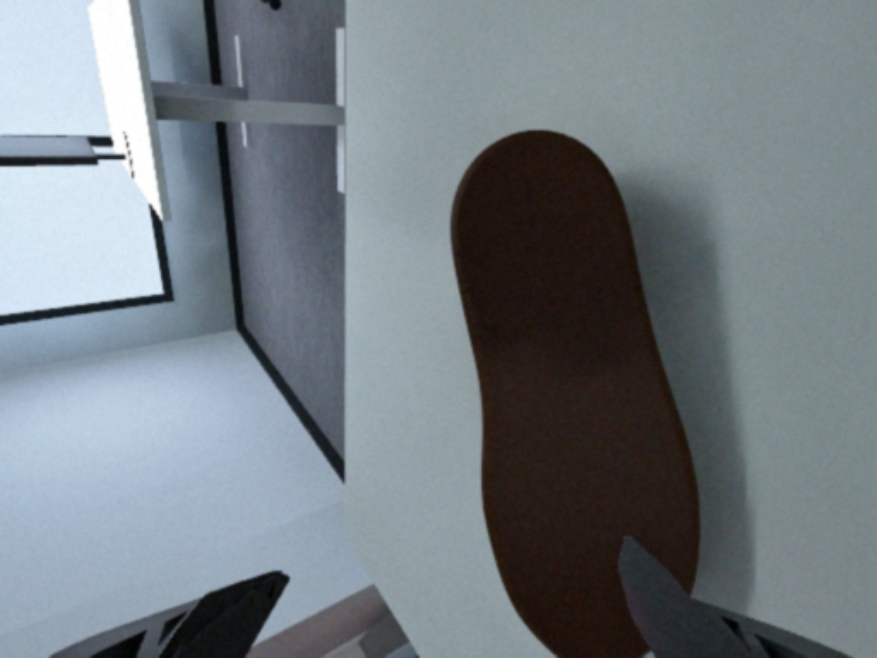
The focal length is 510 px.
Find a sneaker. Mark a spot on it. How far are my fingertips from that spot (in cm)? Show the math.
Where the fingertips would meet: at (450, 566), depth ≈ 11.7 cm
Sneaker: at (523, 213), depth ≈ 19.4 cm
Ahead = object depth - fingertip depth = 19.4 - 11.7 = 7.7 cm
Right of the fingertips ≈ 2.9 cm
Down from the fingertips ≈ -9.9 cm
Distance = √(ahead² + right² + down²) = √(7.7² + 2.9² + (-9.9)²) = 12.9 cm
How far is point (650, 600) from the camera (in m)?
0.103
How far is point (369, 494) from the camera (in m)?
0.543
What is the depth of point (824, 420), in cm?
17.5
